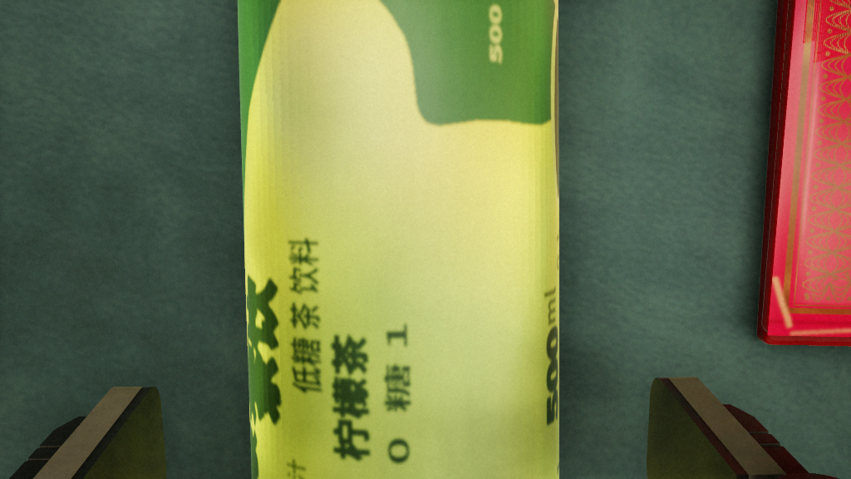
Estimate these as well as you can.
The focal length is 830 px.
Which ways, and how much each, should the gripper shift so its fingertips land on the spot at pixel 9,298? Answer: 0.090 m left, 0.011 m up and 0.043 m forward
Fingertips to the spot at pixel 86,325: how far? Answer: Approx. 0.084 m
Left/right offset of the spot at pixel 700,238 with respect to the end effector? Answer: 0.069 m right
Quick check: fingertips to the spot at pixel 700,238, along the approach axis, how far? Answer: Approx. 0.045 m
